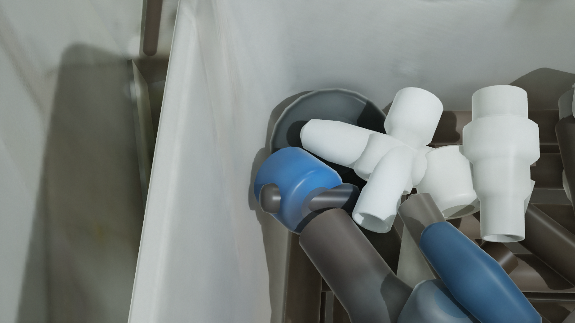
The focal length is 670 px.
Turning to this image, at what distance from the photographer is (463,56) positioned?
0.373m

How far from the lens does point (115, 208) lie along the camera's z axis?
0.782m

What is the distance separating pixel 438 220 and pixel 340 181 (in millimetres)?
56

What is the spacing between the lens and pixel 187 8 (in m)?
0.272

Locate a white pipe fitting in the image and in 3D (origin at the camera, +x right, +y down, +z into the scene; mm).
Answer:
[458,176], at (84, 7, 330)

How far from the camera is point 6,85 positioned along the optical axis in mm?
573

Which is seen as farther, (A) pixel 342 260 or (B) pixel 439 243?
(A) pixel 342 260

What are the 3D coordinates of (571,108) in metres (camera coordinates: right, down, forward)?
(0.153, -0.028, 0.363)

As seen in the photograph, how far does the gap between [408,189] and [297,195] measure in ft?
0.191

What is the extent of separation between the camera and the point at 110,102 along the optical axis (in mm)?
873

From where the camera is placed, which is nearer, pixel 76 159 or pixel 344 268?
pixel 344 268

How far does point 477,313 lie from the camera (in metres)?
0.265

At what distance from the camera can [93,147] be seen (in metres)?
0.758

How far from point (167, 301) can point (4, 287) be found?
301 mm

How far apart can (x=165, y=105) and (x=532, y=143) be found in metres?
0.176

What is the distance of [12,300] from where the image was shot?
19.35 inches

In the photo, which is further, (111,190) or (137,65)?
(137,65)

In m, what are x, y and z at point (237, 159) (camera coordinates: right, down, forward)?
(-0.025, -0.001, 0.332)
